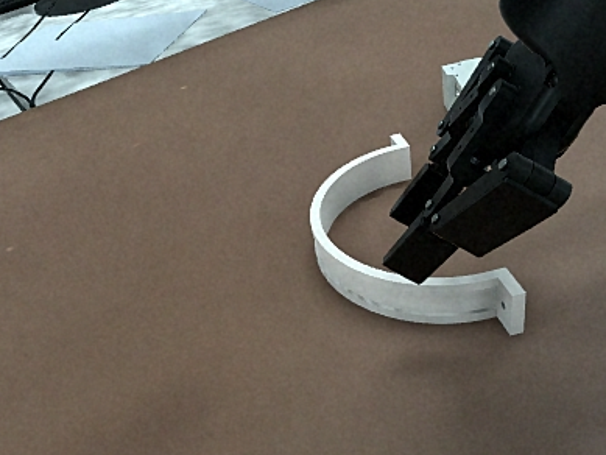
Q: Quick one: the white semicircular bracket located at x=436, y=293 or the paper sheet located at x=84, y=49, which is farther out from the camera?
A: paper sheet
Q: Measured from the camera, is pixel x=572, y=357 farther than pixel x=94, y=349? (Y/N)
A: N.
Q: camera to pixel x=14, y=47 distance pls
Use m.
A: 0.976
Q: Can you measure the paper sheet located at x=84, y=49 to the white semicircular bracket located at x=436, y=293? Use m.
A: 0.716
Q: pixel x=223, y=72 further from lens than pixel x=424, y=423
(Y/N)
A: Y.
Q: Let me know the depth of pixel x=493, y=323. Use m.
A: 0.365
